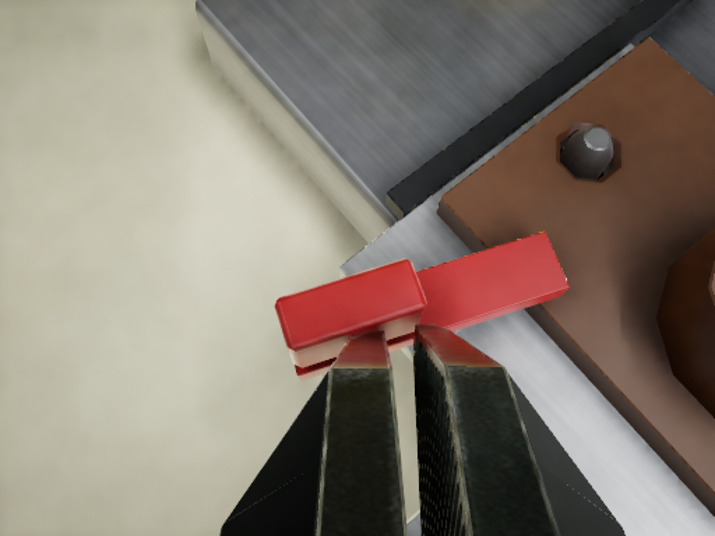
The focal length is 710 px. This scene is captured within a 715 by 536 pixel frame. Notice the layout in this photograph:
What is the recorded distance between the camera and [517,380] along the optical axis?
0.119m

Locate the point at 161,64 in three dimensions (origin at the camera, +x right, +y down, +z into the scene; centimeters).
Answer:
(-4.8, -4.9, 17.3)

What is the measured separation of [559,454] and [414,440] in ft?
0.273

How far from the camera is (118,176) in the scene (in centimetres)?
16.3

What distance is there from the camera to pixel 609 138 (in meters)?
0.120

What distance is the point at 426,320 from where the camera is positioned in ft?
0.357

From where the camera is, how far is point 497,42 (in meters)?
0.147

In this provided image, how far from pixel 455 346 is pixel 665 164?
0.064 m

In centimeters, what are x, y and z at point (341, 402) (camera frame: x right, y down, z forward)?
(-0.1, 1.2, 6.5)

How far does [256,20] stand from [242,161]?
0.032 meters

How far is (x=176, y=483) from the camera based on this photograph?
5.61 inches

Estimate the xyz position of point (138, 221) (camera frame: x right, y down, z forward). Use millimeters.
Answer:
(-49, -11, 160)

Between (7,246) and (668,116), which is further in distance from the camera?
(7,246)

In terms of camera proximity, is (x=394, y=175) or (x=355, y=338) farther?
(x=394, y=175)

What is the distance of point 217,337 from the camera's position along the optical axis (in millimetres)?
152

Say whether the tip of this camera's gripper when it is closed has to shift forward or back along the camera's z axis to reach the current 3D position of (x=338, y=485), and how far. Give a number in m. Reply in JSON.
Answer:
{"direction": "back", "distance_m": 0.045}

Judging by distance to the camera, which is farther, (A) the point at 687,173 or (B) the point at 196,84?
(B) the point at 196,84

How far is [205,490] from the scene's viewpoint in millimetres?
142

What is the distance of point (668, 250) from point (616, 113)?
2.7cm

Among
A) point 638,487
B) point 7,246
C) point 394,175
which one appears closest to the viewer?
point 638,487

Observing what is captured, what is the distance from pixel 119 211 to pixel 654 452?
12.0cm

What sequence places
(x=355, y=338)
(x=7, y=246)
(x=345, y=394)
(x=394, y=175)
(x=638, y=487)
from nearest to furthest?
(x=345, y=394) → (x=355, y=338) → (x=638, y=487) → (x=394, y=175) → (x=7, y=246)

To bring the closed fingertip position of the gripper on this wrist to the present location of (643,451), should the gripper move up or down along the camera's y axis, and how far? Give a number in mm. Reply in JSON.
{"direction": "down", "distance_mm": 18}

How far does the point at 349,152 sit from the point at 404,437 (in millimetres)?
59

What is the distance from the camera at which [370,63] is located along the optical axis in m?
0.145

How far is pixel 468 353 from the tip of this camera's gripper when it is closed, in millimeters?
23

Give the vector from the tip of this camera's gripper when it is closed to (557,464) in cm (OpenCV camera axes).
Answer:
(1.3, 0.5, -3.8)
